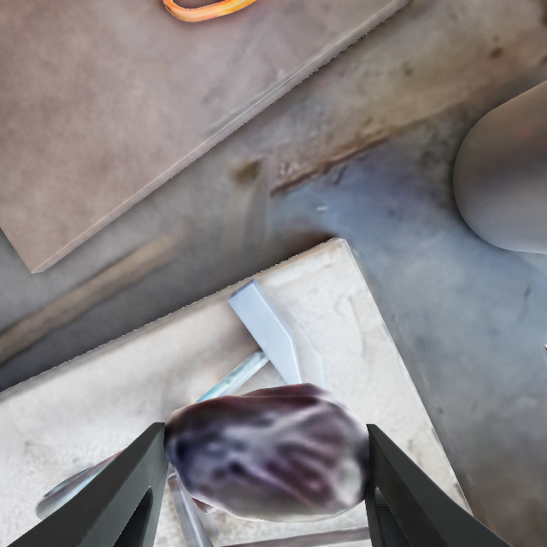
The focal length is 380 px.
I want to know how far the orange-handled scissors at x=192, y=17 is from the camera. It's about 26.9 cm away.
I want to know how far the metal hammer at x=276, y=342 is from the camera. It's about 24.6 cm away.
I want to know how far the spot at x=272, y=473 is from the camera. It's about 9.1 cm away.
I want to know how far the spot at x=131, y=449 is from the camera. It's about 8.5 cm away.
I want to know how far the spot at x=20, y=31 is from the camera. It's about 28.0 cm away.
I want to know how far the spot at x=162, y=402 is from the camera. It's about 27.8 cm away.
